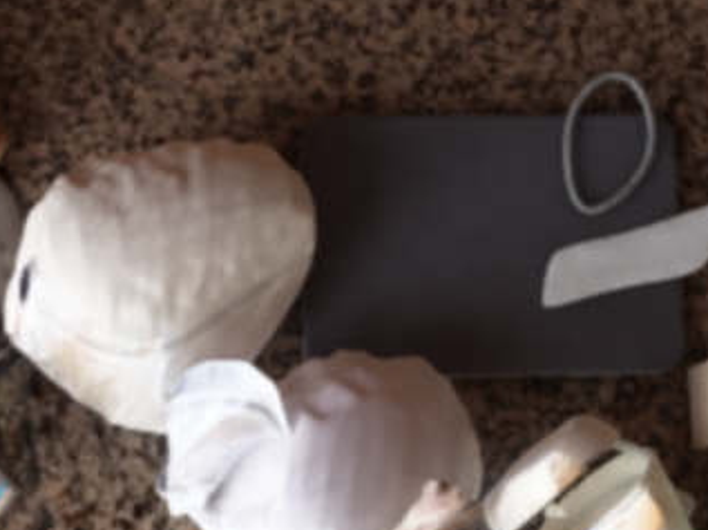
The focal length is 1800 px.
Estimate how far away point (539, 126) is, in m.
1.58
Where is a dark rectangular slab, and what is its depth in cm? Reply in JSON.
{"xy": [447, 191], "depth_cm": 156.8}
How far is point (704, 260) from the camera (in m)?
1.56
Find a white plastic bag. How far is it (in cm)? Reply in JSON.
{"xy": [307, 493], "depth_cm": 135.0}
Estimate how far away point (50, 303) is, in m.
1.41
